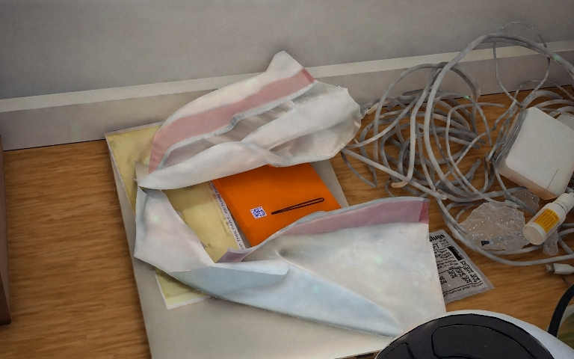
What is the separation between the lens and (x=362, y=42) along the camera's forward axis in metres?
0.948

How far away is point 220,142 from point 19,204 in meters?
0.205

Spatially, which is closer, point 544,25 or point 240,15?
point 240,15

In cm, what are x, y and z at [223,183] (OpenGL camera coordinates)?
(-6.1, -0.4, -85.3)

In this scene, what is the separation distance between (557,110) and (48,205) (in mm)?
542

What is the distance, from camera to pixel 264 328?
0.763 m

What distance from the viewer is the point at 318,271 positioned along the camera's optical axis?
0.783 metres

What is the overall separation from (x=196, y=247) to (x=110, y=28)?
0.237 metres

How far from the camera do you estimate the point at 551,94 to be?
3.345ft

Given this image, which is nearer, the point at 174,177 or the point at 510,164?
the point at 174,177

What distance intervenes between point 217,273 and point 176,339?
65 mm

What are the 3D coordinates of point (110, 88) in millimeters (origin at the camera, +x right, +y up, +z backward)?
(-179, 92, -901)

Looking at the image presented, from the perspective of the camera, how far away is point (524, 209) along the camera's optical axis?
891 millimetres

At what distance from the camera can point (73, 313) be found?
2.546 feet

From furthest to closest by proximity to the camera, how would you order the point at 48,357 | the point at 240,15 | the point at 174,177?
the point at 240,15
the point at 174,177
the point at 48,357

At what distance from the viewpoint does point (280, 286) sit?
770 millimetres

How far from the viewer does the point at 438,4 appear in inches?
36.94
